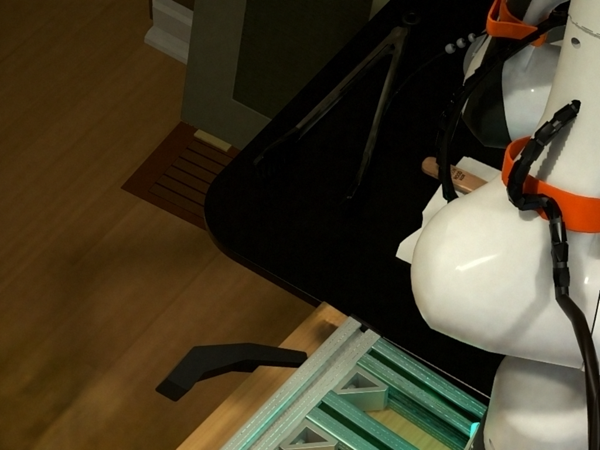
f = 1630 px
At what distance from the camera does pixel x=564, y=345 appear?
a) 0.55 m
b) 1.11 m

b

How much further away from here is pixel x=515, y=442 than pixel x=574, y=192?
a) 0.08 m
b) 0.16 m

b

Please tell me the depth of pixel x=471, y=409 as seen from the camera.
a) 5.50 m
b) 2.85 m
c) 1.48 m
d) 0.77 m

c

